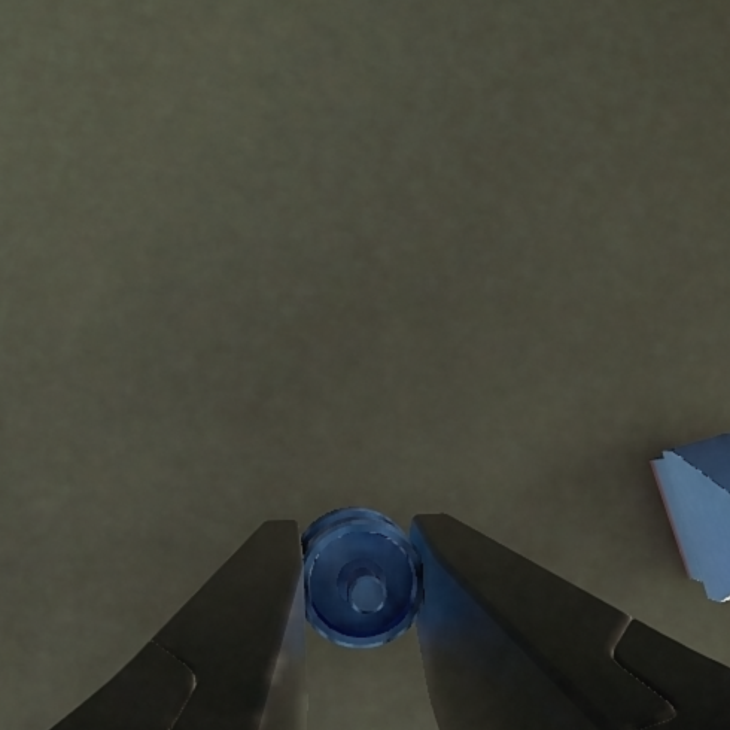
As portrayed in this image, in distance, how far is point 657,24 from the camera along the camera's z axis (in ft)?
0.499

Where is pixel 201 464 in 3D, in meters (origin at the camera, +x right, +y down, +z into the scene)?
(-0.025, 0.015, 0.138)

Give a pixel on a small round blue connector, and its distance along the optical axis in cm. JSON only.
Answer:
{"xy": [371, 557], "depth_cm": 10.1}

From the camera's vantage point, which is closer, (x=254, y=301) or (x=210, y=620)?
(x=210, y=620)

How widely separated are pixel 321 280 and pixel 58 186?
4.2 centimetres

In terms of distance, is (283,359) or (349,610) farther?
(283,359)

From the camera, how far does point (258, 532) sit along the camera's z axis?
0.329 feet

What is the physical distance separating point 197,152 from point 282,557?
75mm

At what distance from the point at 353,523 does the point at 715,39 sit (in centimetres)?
10.2

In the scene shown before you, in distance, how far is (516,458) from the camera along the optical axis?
14.3 centimetres

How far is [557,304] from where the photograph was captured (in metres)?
0.146

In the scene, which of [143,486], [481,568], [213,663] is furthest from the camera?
[143,486]

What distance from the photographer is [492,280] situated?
14.5 centimetres

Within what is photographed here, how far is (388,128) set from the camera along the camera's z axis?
0.146 metres

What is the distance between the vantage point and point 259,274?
0.466 feet

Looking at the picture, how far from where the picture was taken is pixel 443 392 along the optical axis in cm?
14.3

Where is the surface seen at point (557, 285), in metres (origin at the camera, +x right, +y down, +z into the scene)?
(0.029, -0.012, 0.146)

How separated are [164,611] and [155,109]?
0.076 m
